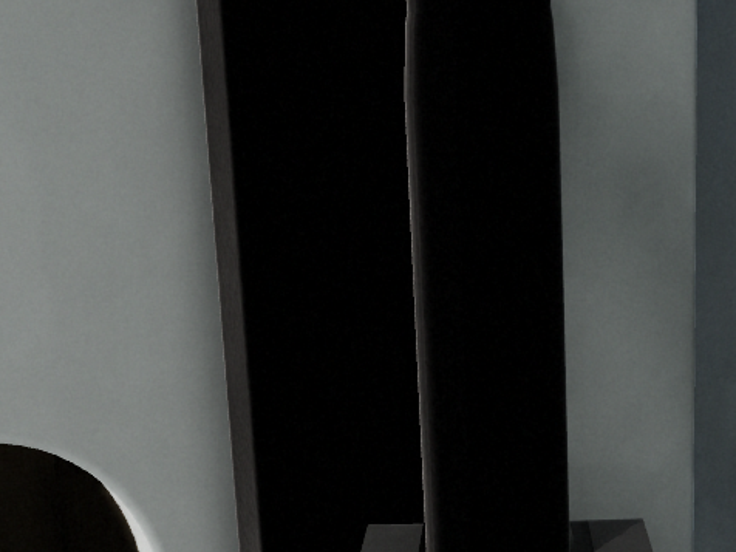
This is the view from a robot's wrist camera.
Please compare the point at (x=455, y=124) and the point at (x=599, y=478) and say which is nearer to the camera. point at (x=455, y=124)
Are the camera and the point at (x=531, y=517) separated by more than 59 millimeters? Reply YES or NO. YES
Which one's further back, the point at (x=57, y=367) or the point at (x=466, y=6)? point at (x=57, y=367)
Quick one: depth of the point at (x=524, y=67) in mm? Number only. 131
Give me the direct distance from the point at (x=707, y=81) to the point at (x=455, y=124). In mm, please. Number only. 151
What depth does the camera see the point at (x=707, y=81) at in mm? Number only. 271
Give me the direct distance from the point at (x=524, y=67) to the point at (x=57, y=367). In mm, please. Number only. 54
